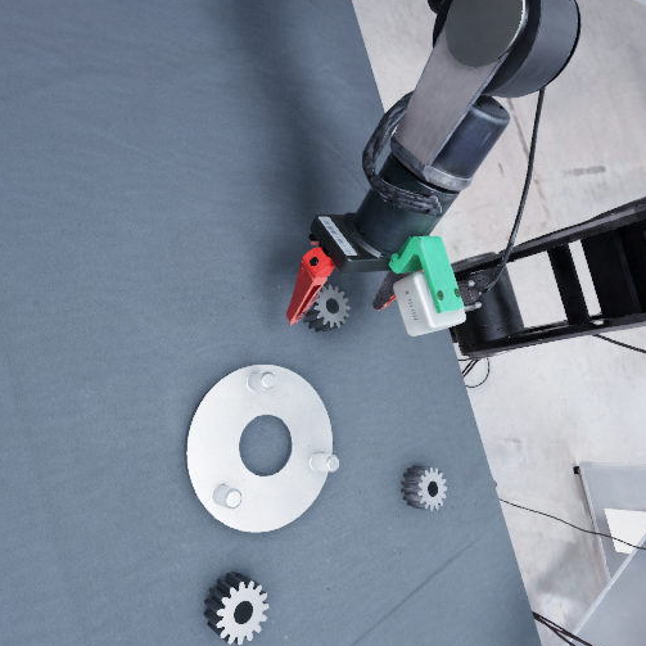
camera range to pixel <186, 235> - 39.4 cm
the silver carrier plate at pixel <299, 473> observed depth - 40.5 cm
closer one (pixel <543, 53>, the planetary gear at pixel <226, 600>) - pixel <543, 53>
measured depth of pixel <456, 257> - 205.3 cm
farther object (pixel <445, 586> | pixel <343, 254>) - pixel <445, 586>
